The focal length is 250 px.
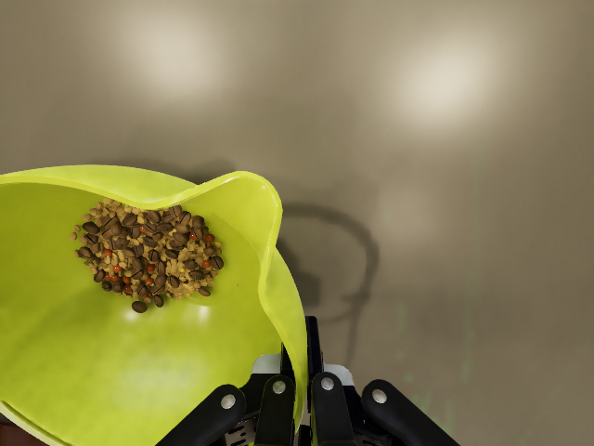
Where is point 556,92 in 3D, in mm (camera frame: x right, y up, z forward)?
(143, 72, 140)

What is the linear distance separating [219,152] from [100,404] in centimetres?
19.1

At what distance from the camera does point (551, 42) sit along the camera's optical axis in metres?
0.132

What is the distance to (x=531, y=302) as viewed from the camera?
0.193m

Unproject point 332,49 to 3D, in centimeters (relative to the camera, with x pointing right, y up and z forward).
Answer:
(2.0, 9.6, 14.2)

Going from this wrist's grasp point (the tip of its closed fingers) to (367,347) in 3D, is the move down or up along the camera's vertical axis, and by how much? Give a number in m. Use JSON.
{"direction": "down", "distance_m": 0.053}

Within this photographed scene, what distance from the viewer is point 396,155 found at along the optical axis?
0.527 ft

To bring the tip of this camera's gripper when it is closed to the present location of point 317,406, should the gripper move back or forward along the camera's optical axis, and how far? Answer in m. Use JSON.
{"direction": "back", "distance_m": 0.053}

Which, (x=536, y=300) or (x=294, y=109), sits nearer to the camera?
(x=294, y=109)

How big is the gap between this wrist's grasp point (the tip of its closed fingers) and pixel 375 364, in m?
0.135

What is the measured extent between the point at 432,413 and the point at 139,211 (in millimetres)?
320

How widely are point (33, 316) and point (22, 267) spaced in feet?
0.119

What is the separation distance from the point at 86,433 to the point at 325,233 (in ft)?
0.660

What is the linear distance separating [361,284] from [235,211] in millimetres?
143

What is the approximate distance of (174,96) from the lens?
159 millimetres

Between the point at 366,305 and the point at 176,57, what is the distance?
216mm

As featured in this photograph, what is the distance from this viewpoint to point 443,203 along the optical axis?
170mm

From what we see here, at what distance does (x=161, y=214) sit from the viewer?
16.8cm

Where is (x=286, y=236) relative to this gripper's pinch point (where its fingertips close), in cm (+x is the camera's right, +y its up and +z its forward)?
(-1.1, 4.8, 4.7)

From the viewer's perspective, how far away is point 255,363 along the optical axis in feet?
0.362

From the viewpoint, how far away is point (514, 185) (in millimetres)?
161

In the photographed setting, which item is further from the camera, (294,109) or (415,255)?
(415,255)

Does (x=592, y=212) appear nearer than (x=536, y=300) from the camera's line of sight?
Yes

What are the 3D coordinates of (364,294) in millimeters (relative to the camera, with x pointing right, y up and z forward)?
(54, -57, 204)

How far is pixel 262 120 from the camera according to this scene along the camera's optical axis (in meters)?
0.160
